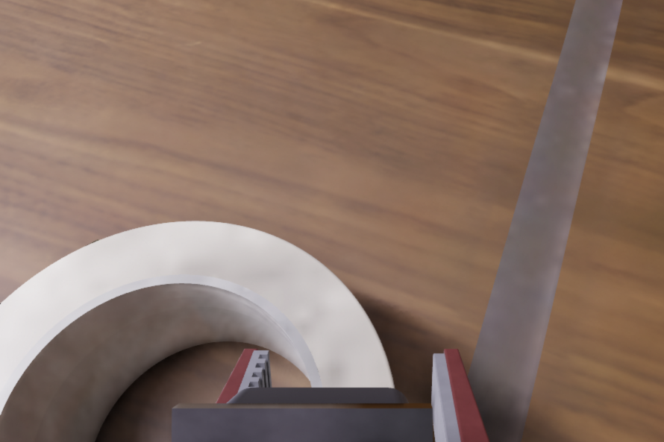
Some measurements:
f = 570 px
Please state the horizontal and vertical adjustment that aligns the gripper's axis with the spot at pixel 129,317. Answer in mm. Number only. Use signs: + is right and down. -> -64, -12
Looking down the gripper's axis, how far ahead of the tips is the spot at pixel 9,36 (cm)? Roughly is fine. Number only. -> 16
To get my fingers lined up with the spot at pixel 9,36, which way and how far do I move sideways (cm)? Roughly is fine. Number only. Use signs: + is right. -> -17
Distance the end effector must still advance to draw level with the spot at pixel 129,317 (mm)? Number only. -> 13
